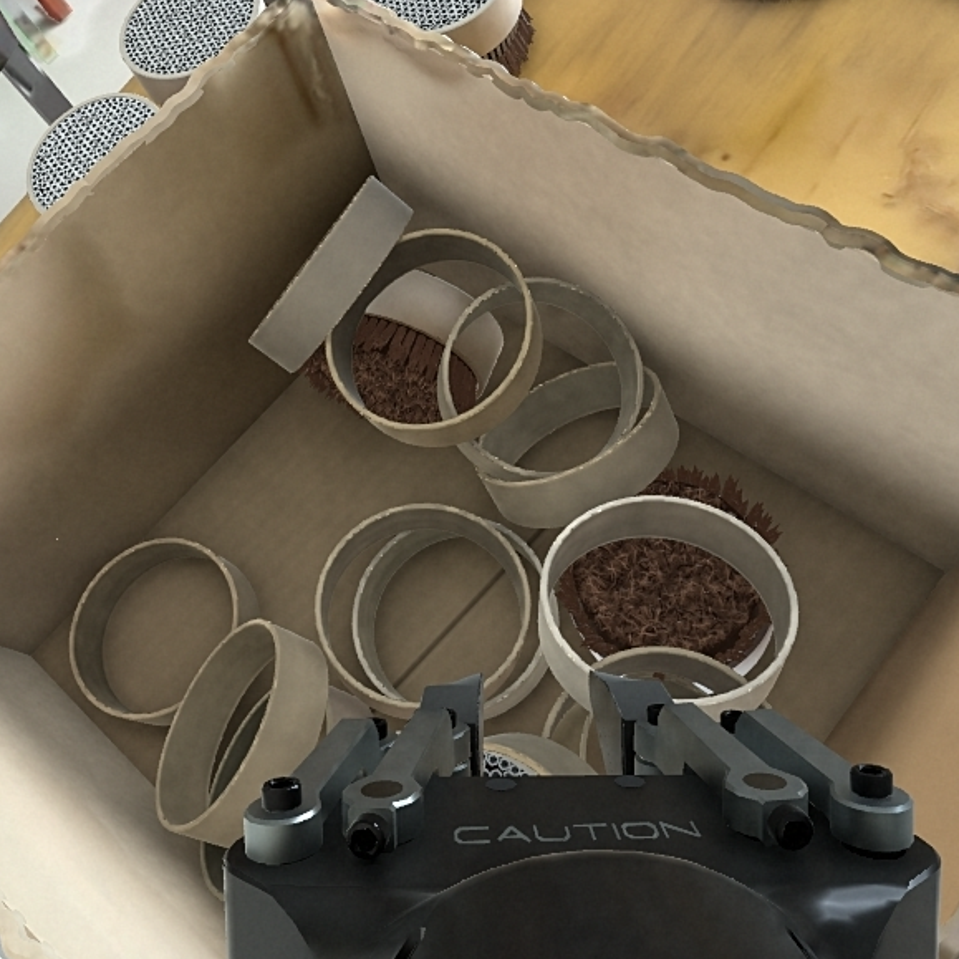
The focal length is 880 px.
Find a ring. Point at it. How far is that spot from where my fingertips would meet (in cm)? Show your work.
Where the fingertips would meet: at (536, 684), depth ≈ 23.1 cm
Ring: at (620, 462), depth ≈ 35.7 cm
Ahead = object depth - fingertip depth = 35.7 - 23.1 = 12.6 cm
Right of the fingertips ≈ 4.1 cm
Down from the fingertips ≈ -6.4 cm
Total distance = √(ahead² + right² + down²) = √(12.6² + 4.1² + (-6.4)²) = 14.7 cm
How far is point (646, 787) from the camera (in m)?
0.134
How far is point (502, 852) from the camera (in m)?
0.114
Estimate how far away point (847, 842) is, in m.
0.112
